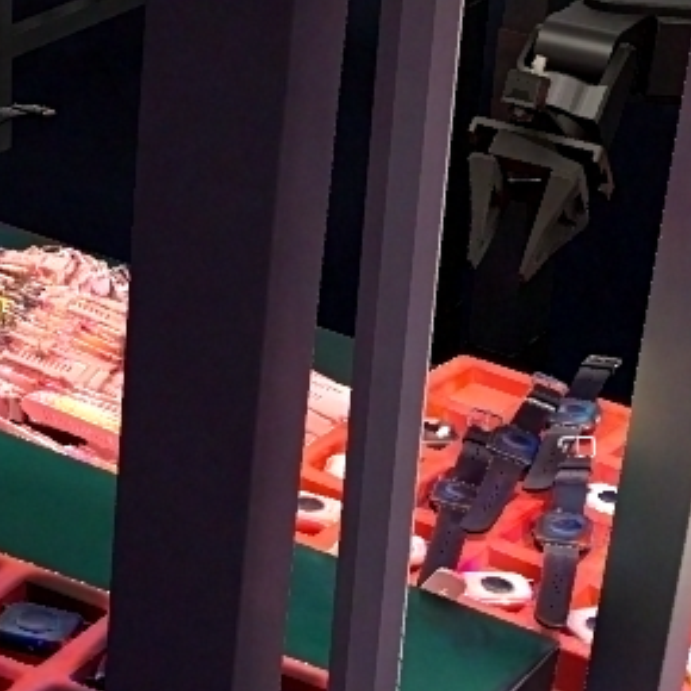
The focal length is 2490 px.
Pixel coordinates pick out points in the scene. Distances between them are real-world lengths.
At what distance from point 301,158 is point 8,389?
98.2 centimetres

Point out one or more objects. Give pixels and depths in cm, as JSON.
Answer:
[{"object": "pink strap", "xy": [48, 368], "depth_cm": 177.4}, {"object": "black watch", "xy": [584, 391], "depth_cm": 176.6}]

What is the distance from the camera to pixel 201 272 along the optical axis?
2.701 feet

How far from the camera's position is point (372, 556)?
83.9 centimetres

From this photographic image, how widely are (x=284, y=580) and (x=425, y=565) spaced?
60.6 cm

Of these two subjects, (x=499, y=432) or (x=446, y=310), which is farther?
(x=446, y=310)

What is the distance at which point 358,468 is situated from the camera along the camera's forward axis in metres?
0.828

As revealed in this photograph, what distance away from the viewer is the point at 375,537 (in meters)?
0.836

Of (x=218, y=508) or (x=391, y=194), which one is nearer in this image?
(x=391, y=194)

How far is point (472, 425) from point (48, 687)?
52.4 cm

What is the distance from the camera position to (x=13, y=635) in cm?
127.5

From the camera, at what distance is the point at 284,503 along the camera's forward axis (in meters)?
0.872

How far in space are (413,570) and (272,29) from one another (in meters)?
0.778

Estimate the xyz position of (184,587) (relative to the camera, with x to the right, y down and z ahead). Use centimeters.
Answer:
(-5.6, 8.5, 87.3)

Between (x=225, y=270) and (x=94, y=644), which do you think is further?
(x=94, y=644)

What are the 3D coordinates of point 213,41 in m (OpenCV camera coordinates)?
(-0.042, -0.096, 0.790)

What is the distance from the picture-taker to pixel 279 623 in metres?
0.898

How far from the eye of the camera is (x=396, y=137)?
30.49 inches
